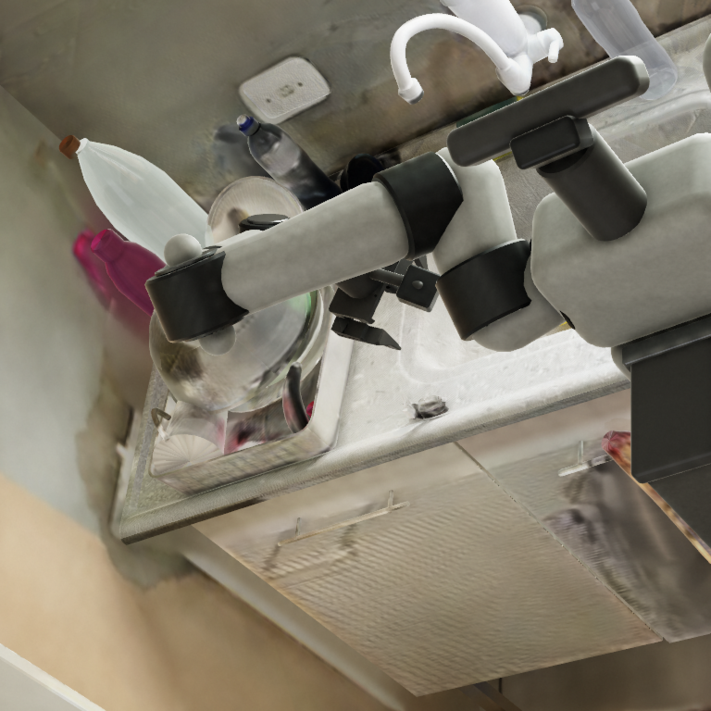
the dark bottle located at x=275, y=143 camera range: 237 centimeters
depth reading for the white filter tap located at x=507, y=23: 216 centimeters
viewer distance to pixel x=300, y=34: 233 centimeters
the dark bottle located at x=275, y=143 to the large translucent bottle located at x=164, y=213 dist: 20 centimeters
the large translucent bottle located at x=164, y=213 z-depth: 245 centimeters
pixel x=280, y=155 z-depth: 238 centimeters
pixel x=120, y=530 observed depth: 236 centimeters
